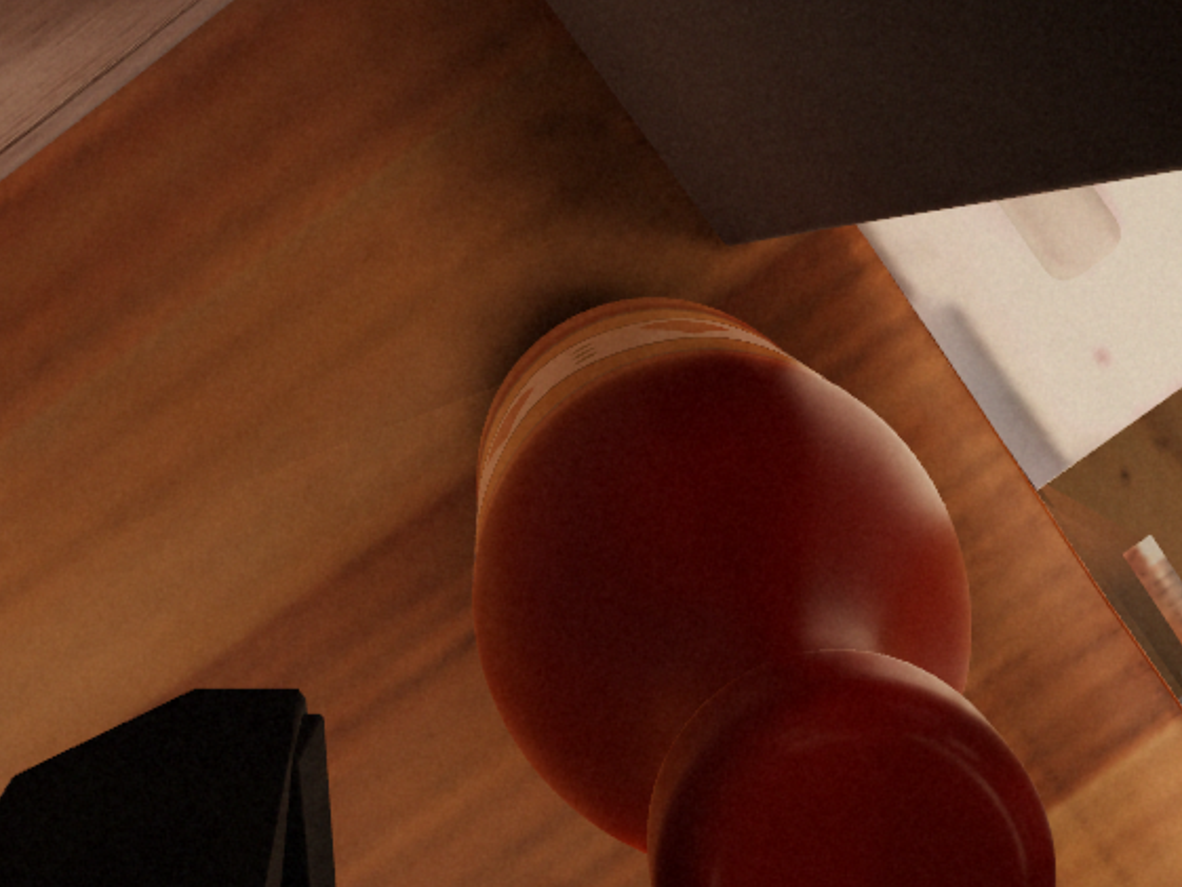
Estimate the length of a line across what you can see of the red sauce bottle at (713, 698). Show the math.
Real size ≈ 2.8 cm
Opposite edges: (527, 758), (970, 616)
Size in pixels = √((970 − 527)² + (758 − 616)²) = 465 px
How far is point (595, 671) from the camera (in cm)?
10.7
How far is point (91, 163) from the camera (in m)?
0.187
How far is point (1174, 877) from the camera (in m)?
0.190
